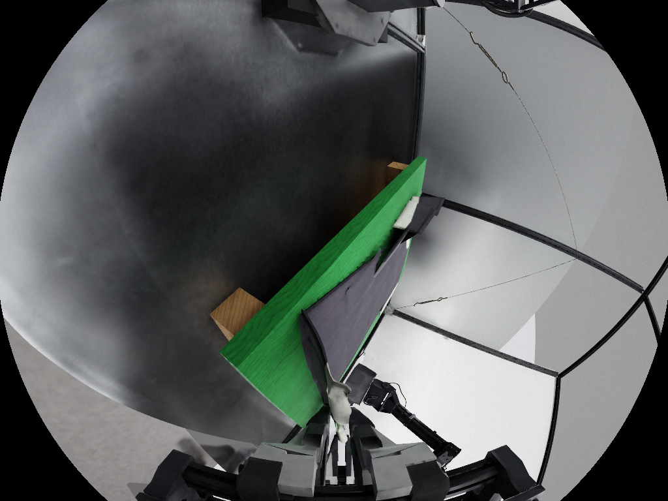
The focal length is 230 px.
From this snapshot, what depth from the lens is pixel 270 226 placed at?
222 millimetres

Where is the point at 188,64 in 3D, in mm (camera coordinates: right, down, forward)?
(-91, -116, 92)

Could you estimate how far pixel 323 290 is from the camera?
0.207 m

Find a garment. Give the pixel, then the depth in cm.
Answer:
(350, 321), 31.0 cm

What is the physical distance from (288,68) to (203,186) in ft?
0.421

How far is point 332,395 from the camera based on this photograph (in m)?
0.124

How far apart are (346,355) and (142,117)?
1.328 feet

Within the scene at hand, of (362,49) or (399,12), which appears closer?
(362,49)

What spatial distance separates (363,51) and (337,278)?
303mm

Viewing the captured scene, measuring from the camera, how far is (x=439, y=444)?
44.5 cm

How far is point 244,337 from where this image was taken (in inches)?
5.79

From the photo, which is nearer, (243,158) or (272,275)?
(243,158)

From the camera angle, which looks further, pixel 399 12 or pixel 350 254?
pixel 399 12

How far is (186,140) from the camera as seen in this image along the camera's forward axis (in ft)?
0.386

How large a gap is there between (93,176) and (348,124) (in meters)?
0.282

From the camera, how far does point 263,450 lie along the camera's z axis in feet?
0.220

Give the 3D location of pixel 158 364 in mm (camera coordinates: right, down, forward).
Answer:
(-149, 97, 141)

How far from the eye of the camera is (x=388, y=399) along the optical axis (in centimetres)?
60.6
